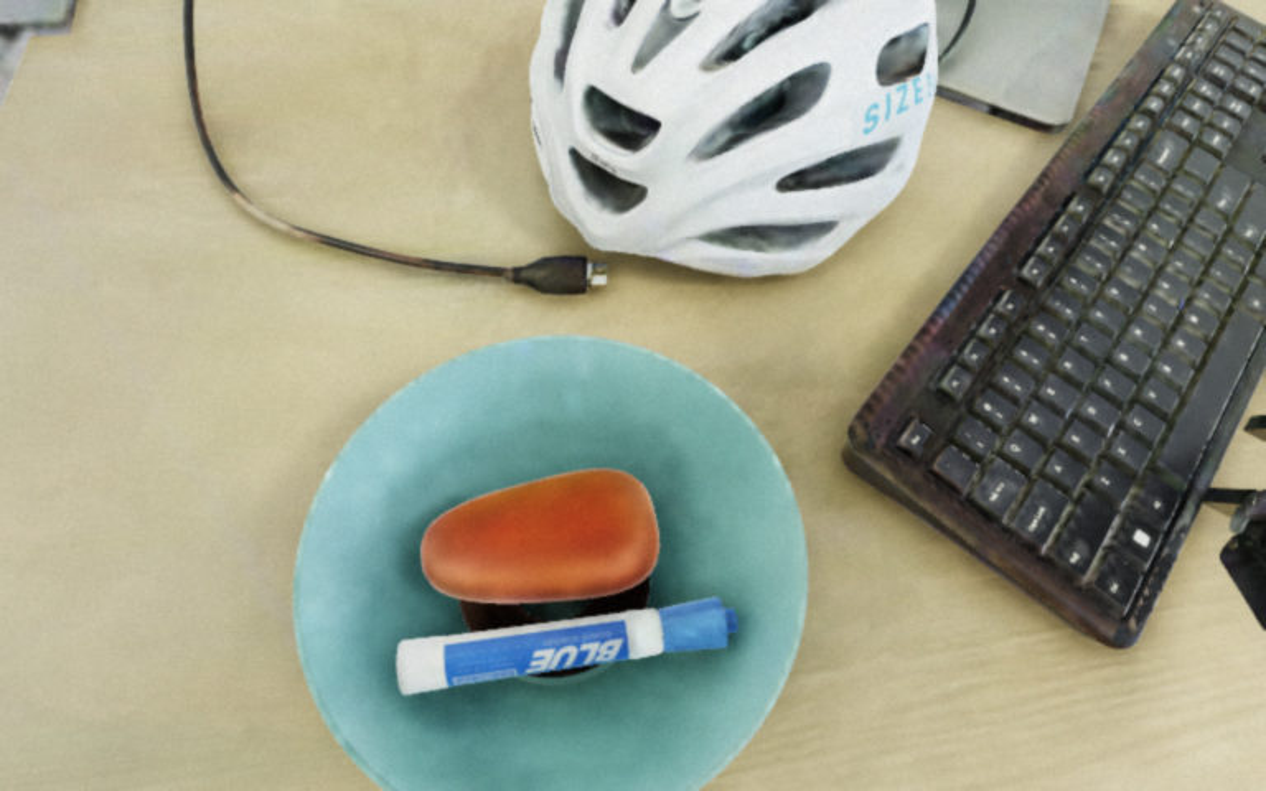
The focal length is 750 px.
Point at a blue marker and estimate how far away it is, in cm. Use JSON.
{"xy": [574, 646], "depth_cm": 26.2}
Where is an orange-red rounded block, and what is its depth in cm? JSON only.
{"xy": [612, 526], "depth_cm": 27.7}
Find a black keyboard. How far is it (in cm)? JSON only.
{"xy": [1134, 241], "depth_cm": 38.7}
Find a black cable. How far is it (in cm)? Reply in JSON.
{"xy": [559, 279], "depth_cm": 37.6}
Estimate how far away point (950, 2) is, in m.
0.513
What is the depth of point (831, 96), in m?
0.321
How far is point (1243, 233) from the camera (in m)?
0.398
